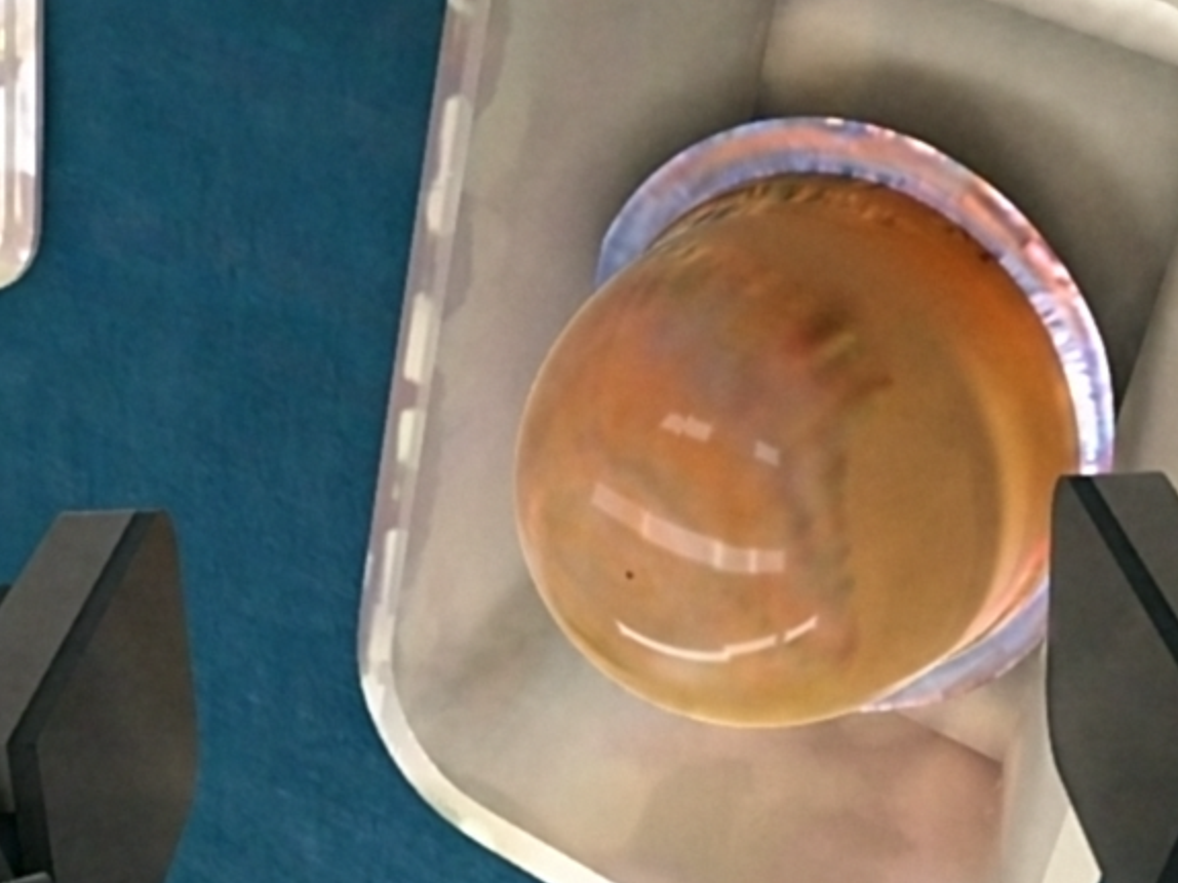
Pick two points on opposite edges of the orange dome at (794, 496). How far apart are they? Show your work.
Real size ≈ 8.5 cm
Opposite edges: (708, 720), (929, 147)
Apparent size = √((929 − 708)² + (720 − 147)²) = 614 px
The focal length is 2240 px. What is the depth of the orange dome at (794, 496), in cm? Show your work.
Distance from the camera = focal length × real size / apparent size = 2240 × 8.5 / 614 = 31.0 cm
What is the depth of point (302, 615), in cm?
44.6
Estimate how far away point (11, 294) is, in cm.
45.8
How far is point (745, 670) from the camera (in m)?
0.289
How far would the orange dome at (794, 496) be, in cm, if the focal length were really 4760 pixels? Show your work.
Distance from the camera = focal length × real size / apparent size = 4760 × 8.5 / 614 = 65.9 cm
